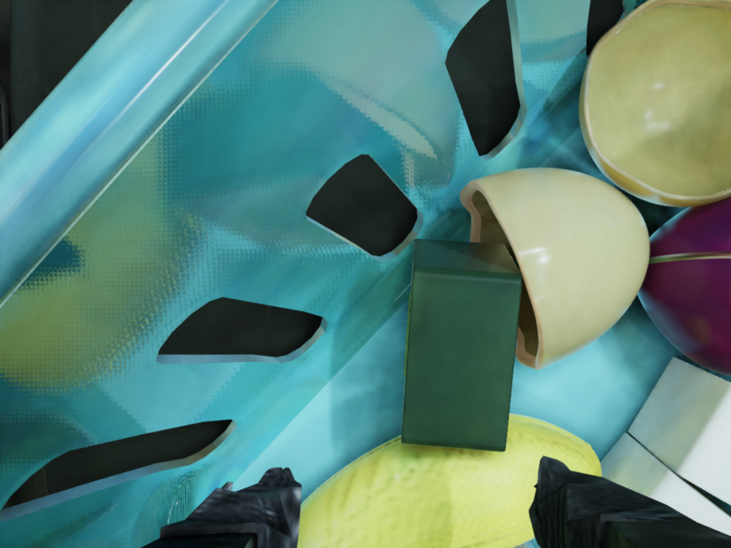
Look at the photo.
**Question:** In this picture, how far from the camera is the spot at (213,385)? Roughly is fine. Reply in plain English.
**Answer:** Looking through the camera, the spot at (213,385) is about 16 cm away.

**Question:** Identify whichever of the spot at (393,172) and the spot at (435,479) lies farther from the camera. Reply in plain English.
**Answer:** Checking the spot at (393,172) against the spot at (435,479), the farther from the camera turns out to be the spot at (435,479).

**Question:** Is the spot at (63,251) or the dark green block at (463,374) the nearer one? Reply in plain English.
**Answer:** Looking at the spot at (63,251) and the dark green block at (463,374), what sits nearer the lens is the spot at (63,251).

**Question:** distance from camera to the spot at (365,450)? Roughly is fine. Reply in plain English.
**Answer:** From where the picture was taken, the spot at (365,450) is about 20 cm away.

